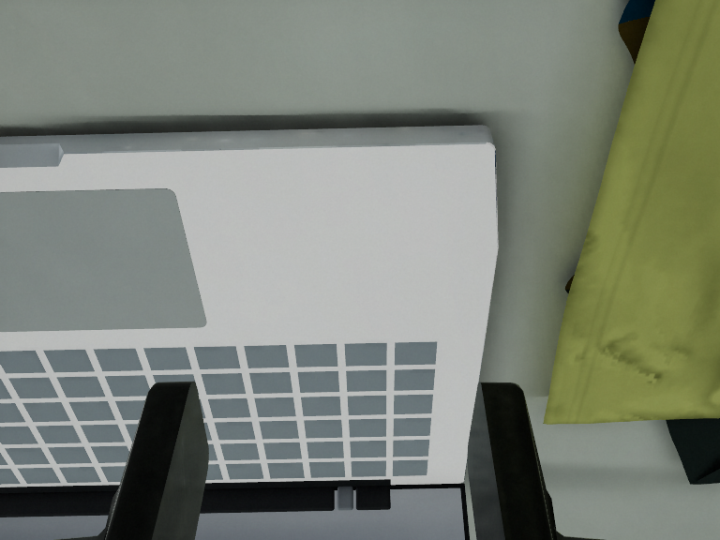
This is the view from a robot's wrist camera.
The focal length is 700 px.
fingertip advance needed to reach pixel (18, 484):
17.6 cm.
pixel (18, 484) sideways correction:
20.3 cm to the left.
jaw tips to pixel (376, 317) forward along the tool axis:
16.6 cm.
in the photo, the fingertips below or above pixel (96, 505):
Above.
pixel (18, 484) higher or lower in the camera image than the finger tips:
Lower.
